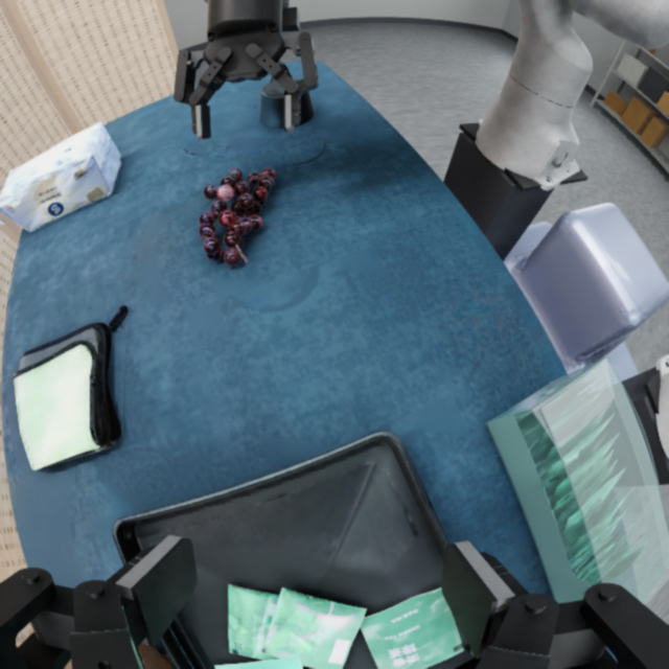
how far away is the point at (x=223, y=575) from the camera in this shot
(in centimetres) 22.8
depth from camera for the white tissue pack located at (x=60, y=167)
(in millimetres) 325
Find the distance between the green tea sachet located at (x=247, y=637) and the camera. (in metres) 0.200
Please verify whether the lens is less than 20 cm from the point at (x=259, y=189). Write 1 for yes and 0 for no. 0
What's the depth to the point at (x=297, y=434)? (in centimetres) 28.4
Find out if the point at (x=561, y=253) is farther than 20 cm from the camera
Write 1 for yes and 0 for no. 1
